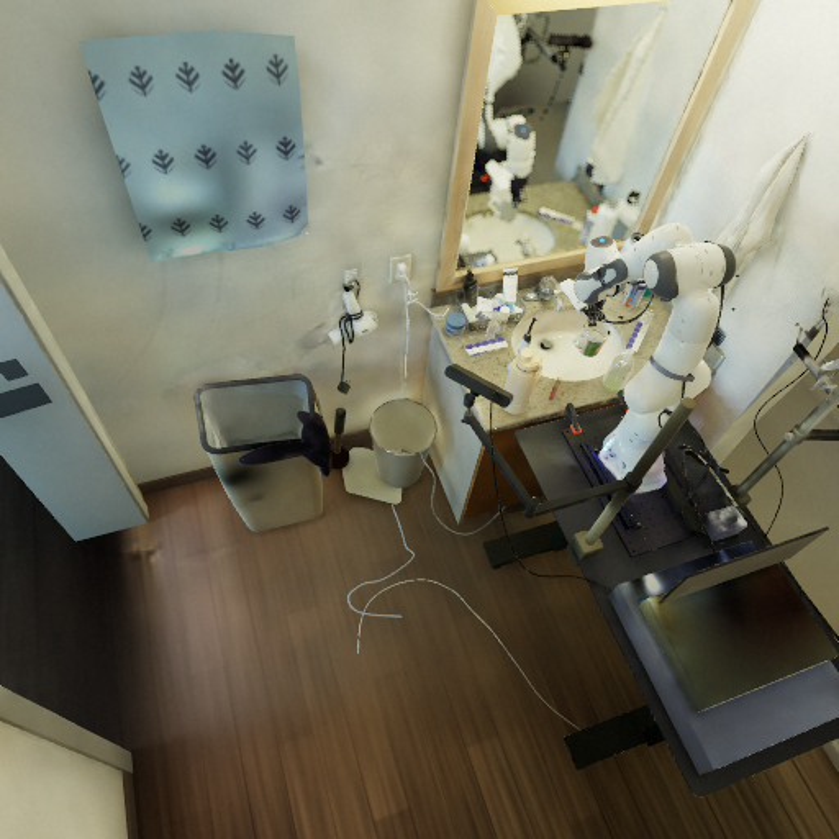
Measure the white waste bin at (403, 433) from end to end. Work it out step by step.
Physical size ≈ 37.2 cm
Edge pixels: (398, 399), (413, 483)
Size in the image = √((413 − 398)² + (483 − 399)²) = 85 px
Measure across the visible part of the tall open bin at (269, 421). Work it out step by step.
Physical size ≈ 41.1 cm
Edge pixels: (211, 463), (329, 434)
Size in the image = √((329 − 211)² + (463 − 434)²) = 122 px
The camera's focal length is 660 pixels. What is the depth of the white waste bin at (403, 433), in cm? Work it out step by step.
Depth = focal length × physical size ÷ size in the image = 660 × 37.2 ÷ 85 = 288.8 cm
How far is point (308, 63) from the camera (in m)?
1.569
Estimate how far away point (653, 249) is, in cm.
166.9
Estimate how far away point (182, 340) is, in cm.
216.1
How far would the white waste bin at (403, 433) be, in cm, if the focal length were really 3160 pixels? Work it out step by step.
Depth = focal length × physical size ÷ size in the image = 3160 × 37.2 ÷ 85 = 1383.0 cm
